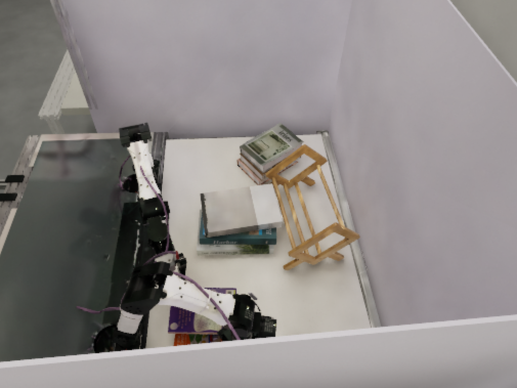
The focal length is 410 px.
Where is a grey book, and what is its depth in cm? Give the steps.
Pixel: (274, 143)
Edge pixels: (249, 161), (291, 131)
Apparent size = sqrt((291 - 249)^2 + (161 - 131)^2) = 52 px
Actual size: about 22.2 cm
Depth = focal length * actual size / apparent size = 410 * 22.2 / 52 = 175.0 cm
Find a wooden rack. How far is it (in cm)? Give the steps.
Pixel: (333, 253)
Edge pixels: (301, 146), (322, 259)
Apparent size = sqrt((322 - 301)^2 + (259 - 146)^2) = 115 px
Actual size: about 40.4 cm
Depth = focal length * actual size / apparent size = 410 * 40.4 / 115 = 144.0 cm
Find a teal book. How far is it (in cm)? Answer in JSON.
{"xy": [261, 234], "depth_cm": 141.9}
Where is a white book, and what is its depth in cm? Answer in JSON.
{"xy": [244, 248], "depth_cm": 142.6}
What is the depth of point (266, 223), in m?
1.411
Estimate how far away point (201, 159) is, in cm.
175.1
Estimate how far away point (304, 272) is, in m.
1.411
